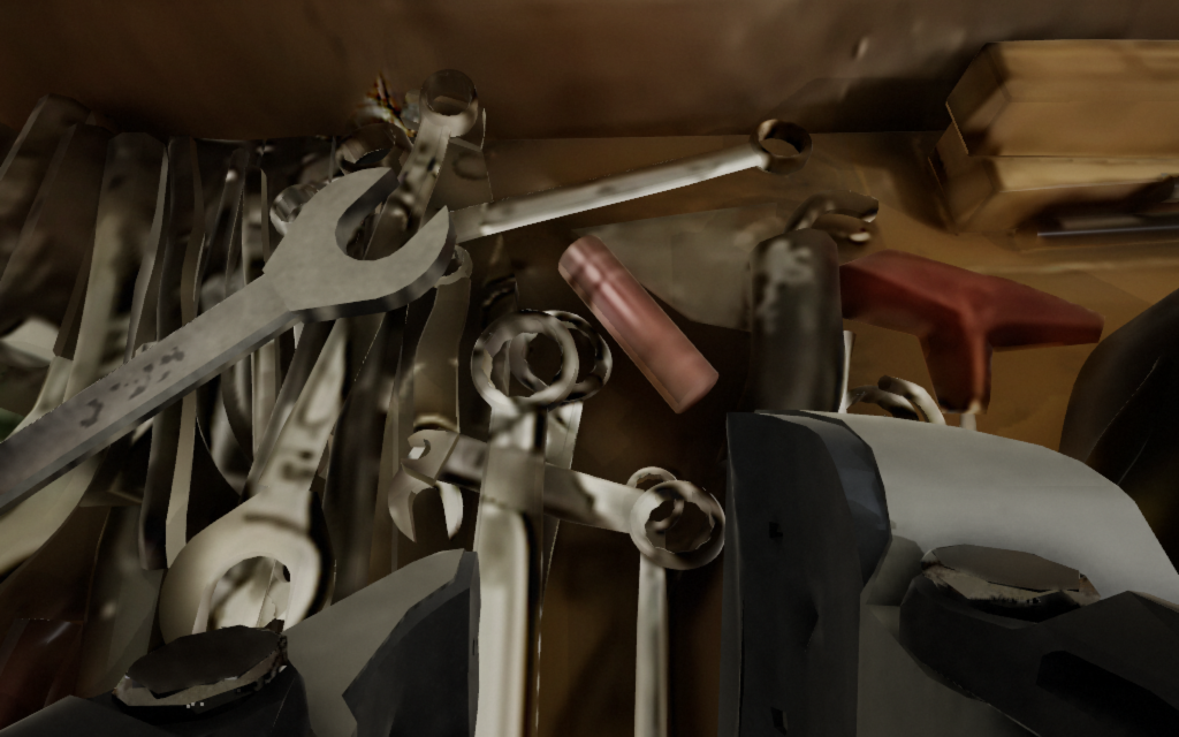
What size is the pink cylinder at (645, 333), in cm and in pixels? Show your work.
Physical size ≈ 6.8 cm
Edges: (568, 246), (702, 399)
Size in pixels = √((702 − 568)² + (399 − 246)²) = 203 px
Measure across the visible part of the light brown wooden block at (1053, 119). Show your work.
Physical size ≈ 6.0 cm
Edges: (1051, 40), (1056, 217)
Size in pixels = √((1056 − 1051)² + (217 − 40)²) = 177 px
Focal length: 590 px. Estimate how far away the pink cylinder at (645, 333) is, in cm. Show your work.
Depth = focal length × physical size ÷ size in pixels = 590 × 6.8 ÷ 203 = 19.8 cm
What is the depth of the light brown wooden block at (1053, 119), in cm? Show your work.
Depth = focal length × physical size ÷ size in pixels = 590 × 6.0 ÷ 177 = 20.0 cm
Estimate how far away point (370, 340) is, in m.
0.17
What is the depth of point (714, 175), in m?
0.24
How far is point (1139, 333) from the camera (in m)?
0.18
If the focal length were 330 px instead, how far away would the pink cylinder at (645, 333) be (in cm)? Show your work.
Depth = focal length × physical size ÷ size in pixels = 330 × 6.8 ÷ 203 = 11.1 cm
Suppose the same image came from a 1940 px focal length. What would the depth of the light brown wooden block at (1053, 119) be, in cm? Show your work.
Depth = focal length × physical size ÷ size in pixels = 1940 × 6.0 ÷ 177 = 65.8 cm
